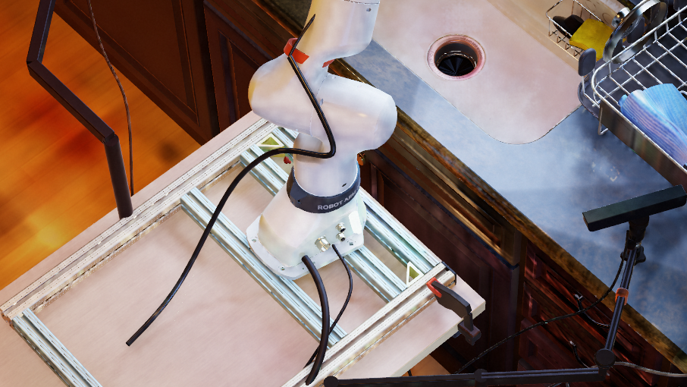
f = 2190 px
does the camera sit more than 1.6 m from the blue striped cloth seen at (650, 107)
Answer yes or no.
yes

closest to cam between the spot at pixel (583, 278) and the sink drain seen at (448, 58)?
the spot at pixel (583, 278)

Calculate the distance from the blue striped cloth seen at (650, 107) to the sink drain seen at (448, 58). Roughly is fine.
about 0.7 m

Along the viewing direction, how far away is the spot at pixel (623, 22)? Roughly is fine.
about 3.9 m

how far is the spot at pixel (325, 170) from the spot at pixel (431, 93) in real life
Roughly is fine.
about 0.4 m

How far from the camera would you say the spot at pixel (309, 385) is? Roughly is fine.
about 3.8 m

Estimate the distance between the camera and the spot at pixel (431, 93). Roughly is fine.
about 4.1 m

